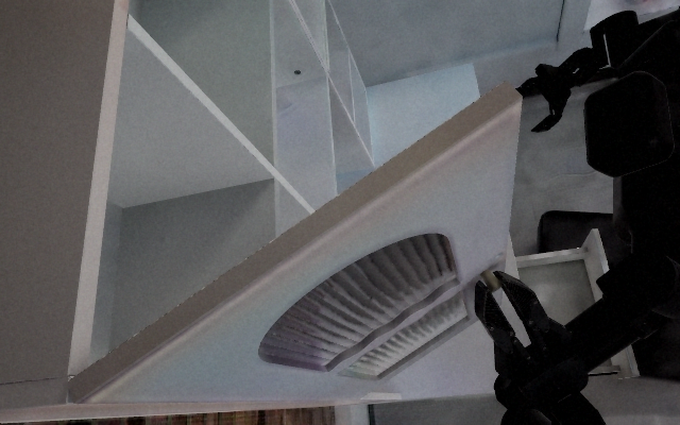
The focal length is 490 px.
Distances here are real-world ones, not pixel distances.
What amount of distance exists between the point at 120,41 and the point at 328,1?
1011 millimetres

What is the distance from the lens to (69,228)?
0.33 m

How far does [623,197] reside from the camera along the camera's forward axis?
2.747 feet

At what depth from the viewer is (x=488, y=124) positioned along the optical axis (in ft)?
0.89

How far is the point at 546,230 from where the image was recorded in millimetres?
1871

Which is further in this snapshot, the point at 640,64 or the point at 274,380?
the point at 640,64

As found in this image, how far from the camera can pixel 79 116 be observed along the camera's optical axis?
0.36 metres

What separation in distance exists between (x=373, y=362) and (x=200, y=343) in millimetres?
446

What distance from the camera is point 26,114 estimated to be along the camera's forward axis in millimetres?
378

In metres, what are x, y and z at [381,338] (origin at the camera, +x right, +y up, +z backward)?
(0.048, -0.144, -0.564)

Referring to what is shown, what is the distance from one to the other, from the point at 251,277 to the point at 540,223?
1.83 m

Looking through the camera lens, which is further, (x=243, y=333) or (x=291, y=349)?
(x=291, y=349)

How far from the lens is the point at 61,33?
40.0 cm

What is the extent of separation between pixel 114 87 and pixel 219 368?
0.739 feet

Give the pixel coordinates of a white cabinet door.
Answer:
[312,294]

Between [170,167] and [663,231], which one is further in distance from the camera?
[663,231]

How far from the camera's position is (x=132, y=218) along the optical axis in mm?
724

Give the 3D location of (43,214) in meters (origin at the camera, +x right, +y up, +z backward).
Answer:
(-0.204, -0.001, -0.338)
